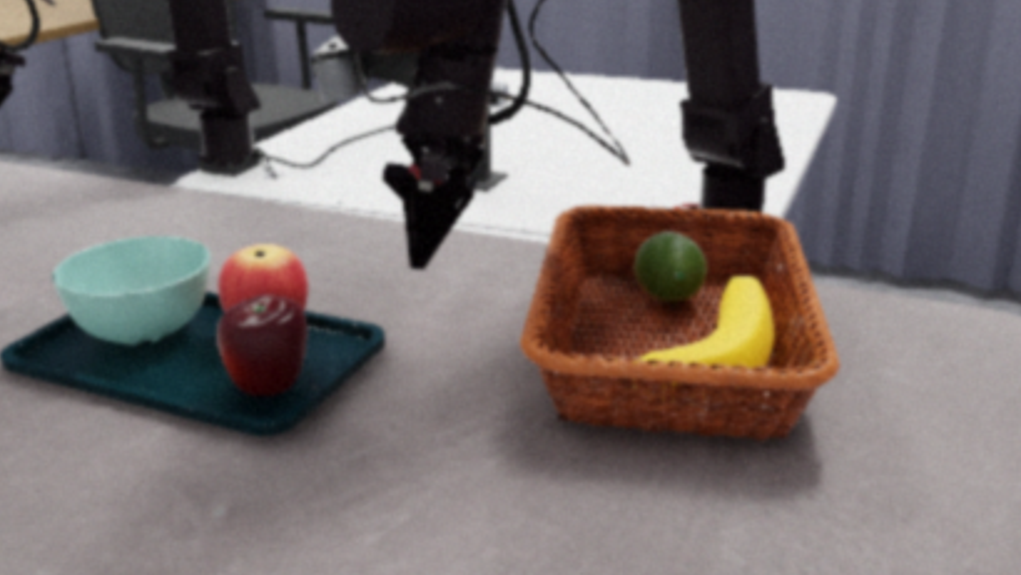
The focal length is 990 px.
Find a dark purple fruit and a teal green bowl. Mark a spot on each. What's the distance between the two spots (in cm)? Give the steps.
Dark purple fruit: pixel (252, 347), depth ≈ 66.9 cm
Teal green bowl: pixel (173, 292), depth ≈ 74.5 cm
Offset across the image ≈ 8.3 cm
Depth offset = 74.5 - 66.9 = 7.6 cm
Total distance = sqrt(offset across the image^2 + depth offset^2) = sqrt(8.3^2 + 7.6^2) = 11.3 cm
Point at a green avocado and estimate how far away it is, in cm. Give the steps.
Location: (671, 257)
Opposite edges: (635, 266), (706, 266)
Span in pixels = 706 - 635 = 71 px
Physical span ≈ 5.6 cm
Distance = focal length * physical span / span in pixels = 990 * 5.6 / 71 = 78.1 cm
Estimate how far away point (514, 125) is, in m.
1.38
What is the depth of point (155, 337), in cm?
76.7
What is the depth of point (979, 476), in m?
0.60
